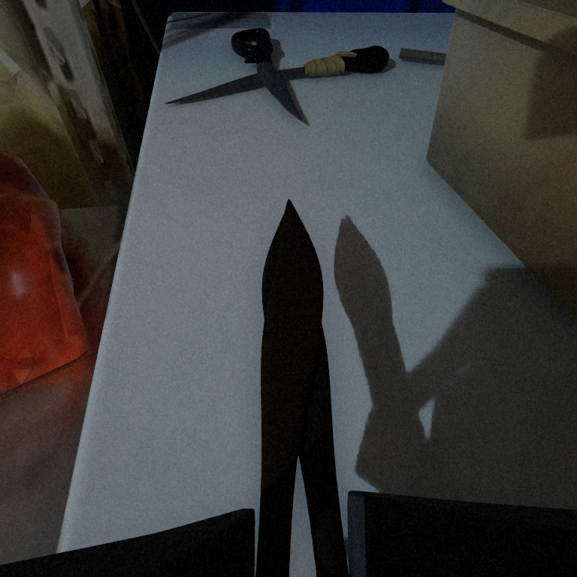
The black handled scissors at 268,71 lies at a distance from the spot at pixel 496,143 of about 230 mm.
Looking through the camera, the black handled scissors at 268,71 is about 310 mm away.
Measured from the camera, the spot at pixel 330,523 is 65 mm away.
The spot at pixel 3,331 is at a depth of 156 mm.
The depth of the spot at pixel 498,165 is 158 mm.
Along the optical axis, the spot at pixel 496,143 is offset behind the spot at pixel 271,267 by 42 mm.
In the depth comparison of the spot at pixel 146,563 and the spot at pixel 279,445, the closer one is the spot at pixel 146,563.
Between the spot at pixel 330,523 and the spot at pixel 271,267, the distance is 73 mm.
